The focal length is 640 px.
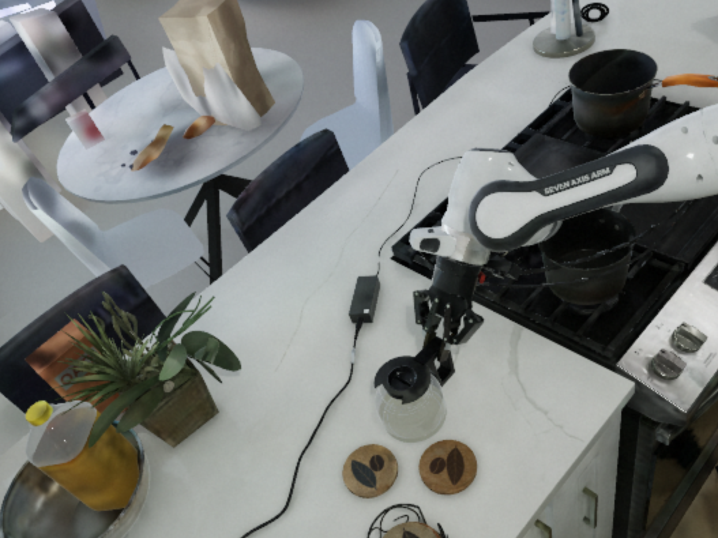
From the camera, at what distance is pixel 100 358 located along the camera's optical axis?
109.1 centimetres

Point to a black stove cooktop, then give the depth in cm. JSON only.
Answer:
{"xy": [512, 305], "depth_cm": 125.0}

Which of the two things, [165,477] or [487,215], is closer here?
[487,215]

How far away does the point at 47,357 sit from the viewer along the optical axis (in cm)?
120.1

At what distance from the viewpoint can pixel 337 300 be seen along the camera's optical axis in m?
1.415

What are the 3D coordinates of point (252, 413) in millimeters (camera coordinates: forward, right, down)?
(1254, -211, 287)

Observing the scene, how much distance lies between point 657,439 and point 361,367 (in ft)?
1.885

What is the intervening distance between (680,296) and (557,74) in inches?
34.73

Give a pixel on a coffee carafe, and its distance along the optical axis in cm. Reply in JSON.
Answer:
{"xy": [414, 406], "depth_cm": 102.9}

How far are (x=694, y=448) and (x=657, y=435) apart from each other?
1.348 feet

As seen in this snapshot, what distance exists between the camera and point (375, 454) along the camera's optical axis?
1111 millimetres

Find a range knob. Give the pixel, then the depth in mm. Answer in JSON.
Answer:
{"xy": [690, 343], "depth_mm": 1101}

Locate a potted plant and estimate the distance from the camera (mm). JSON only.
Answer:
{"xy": [180, 390], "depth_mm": 1168}

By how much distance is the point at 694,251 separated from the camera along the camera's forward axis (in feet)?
4.014

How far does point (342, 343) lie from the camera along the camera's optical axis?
1.321 meters

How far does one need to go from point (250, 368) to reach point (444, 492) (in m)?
0.507

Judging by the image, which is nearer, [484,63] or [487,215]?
[487,215]

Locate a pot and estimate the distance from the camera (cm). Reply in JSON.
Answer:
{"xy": [609, 83], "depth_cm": 159.1}

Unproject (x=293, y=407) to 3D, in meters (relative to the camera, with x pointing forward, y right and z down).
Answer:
(1.238, -0.128, 0.272)

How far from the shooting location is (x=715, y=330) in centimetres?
113.8

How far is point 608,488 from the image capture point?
132.5cm

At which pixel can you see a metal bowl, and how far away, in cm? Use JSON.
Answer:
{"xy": [34, 526], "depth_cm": 114.9}
